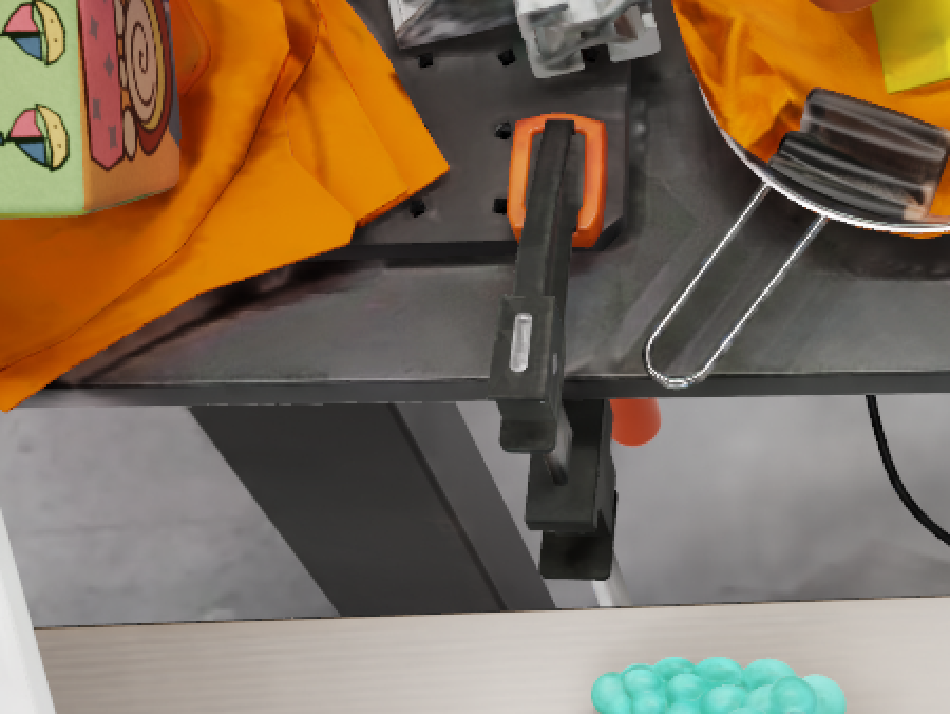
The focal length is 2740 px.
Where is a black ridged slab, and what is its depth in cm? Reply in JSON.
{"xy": [839, 163], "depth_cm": 80.6}
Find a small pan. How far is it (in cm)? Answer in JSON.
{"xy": [839, 214], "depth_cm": 79.9}
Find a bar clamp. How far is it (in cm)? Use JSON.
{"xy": [535, 345], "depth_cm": 76.6}
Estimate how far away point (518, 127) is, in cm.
81.9
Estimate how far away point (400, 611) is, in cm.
126.8
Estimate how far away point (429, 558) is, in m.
1.20
